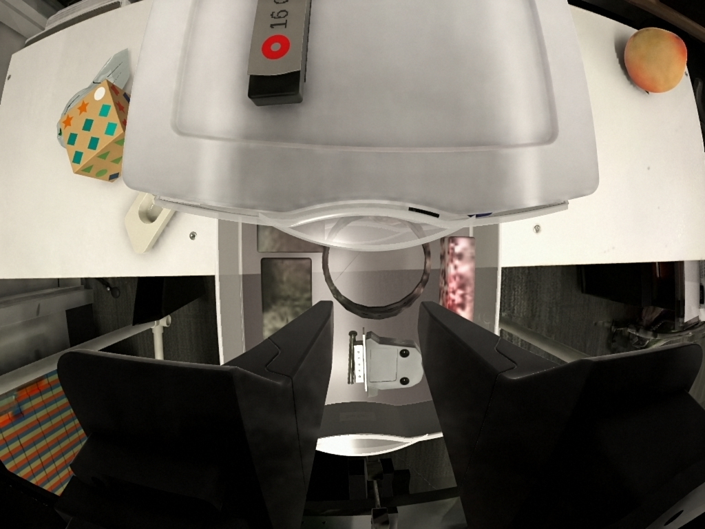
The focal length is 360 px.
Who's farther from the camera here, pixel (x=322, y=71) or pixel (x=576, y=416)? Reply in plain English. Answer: Comparing pixel (x=576, y=416) and pixel (x=322, y=71), the more distant object is pixel (x=322, y=71).
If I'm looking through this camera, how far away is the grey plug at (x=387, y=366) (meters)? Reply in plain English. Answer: The camera is separated from the grey plug at (x=387, y=366) by 0.206 meters.
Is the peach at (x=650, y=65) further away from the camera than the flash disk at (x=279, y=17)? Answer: yes
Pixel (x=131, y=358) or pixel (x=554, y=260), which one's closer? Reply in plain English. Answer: In the comparison between pixel (x=554, y=260) and pixel (x=131, y=358), the closer to the camera is pixel (x=131, y=358).
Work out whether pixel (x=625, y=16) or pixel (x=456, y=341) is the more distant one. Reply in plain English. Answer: Ranking pixel (x=625, y=16) and pixel (x=456, y=341) by depth, the farther comes out as pixel (x=625, y=16).
